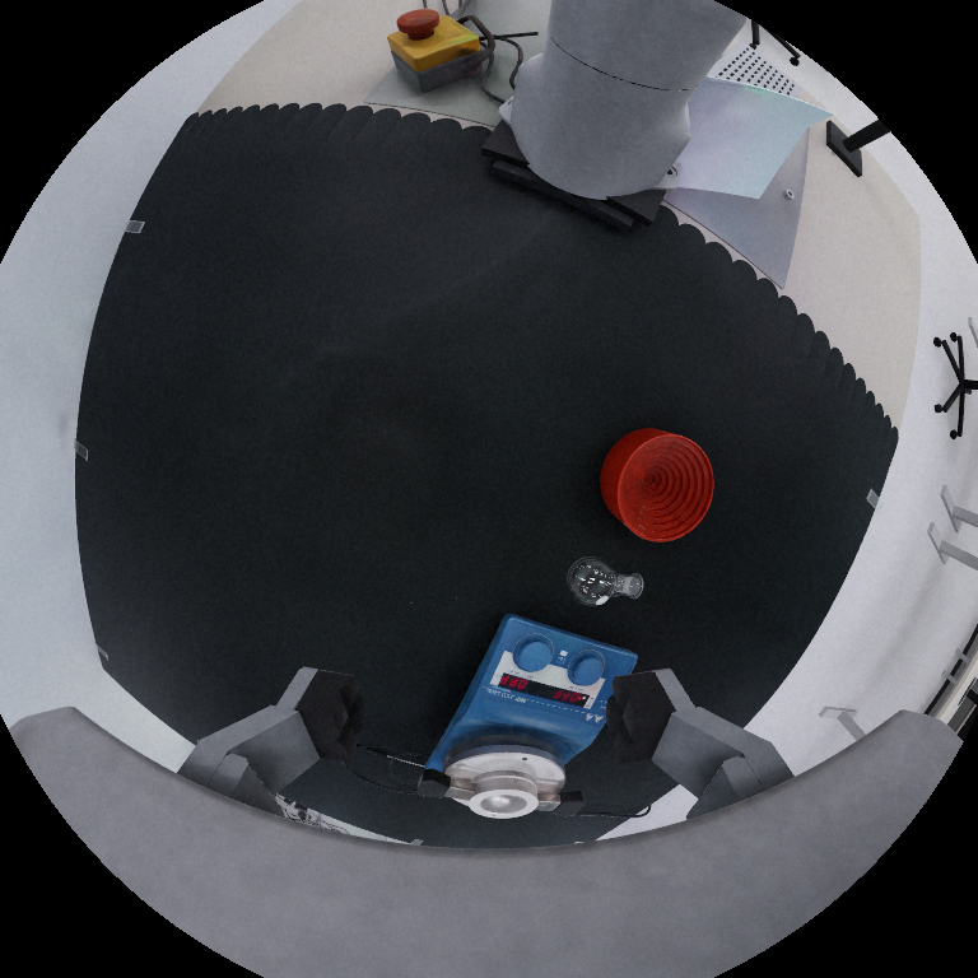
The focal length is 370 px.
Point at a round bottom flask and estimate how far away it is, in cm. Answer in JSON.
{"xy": [582, 574], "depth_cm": 31.8}
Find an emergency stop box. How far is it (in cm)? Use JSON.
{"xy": [434, 71], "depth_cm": 20.3}
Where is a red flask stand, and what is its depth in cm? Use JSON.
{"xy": [642, 484], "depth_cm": 32.5}
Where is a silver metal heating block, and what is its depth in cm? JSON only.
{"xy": [478, 772], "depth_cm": 32.1}
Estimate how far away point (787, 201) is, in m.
0.249
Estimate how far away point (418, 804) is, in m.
0.479
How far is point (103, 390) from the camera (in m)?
0.316
